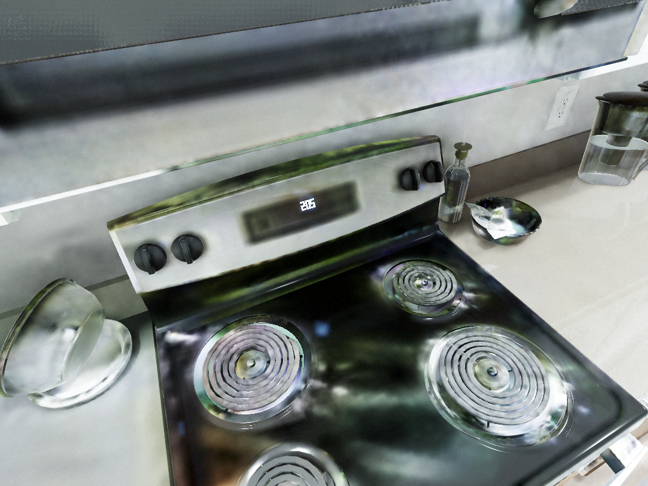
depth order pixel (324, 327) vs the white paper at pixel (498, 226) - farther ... The white paper at pixel (498, 226)
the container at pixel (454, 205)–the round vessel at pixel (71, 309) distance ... 902 mm
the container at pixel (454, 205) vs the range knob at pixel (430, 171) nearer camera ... The range knob
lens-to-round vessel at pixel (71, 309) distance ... 634 mm
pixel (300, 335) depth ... 780 mm
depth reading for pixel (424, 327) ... 778 mm
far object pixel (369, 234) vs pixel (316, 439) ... Pixel (369, 234)
